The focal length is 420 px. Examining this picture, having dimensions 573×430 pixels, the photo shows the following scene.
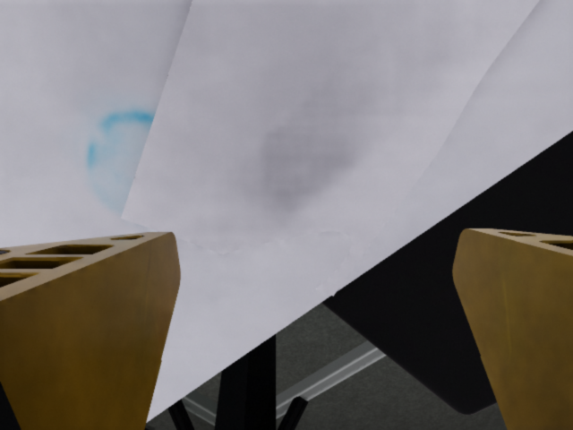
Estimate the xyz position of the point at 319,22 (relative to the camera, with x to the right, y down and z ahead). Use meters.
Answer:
(0.011, -0.064, 0.139)

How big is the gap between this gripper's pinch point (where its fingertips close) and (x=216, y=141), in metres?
0.079

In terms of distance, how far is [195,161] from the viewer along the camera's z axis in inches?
6.55

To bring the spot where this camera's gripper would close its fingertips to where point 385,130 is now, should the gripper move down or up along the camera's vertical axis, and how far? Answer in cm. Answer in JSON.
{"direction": "up", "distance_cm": 4.3}

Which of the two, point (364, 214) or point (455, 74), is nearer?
point (455, 74)

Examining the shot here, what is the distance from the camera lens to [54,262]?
0.215 ft

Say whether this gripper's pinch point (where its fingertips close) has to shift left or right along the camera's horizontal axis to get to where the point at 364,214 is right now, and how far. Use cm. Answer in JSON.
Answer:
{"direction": "right", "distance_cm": 2.6}

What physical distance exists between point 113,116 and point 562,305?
0.496ft

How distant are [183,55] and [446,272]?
37.1 cm

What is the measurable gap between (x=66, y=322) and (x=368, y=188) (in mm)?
138

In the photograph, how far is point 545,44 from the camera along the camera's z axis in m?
0.146

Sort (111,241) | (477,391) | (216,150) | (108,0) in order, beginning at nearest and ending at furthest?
(111,241) < (108,0) < (216,150) < (477,391)

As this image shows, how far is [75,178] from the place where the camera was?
170 mm

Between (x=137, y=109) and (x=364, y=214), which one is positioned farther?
(x=364, y=214)

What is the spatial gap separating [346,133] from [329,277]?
0.073 metres

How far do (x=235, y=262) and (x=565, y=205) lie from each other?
0.350 metres

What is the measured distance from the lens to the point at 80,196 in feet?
0.573

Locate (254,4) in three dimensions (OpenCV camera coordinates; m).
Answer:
(-0.010, -0.069, 0.136)

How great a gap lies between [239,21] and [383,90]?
0.185 feet

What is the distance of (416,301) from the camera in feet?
1.488

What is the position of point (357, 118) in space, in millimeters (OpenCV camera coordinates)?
(27, -37, 158)

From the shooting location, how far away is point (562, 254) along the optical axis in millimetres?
66

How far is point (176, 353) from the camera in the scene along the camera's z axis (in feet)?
0.743

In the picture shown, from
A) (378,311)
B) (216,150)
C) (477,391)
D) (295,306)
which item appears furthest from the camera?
(477,391)

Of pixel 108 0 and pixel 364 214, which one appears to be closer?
pixel 108 0

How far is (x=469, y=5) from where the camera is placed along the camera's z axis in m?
0.137

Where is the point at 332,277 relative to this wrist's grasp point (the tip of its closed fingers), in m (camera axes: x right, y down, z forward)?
(0.014, 0.020, 0.097)
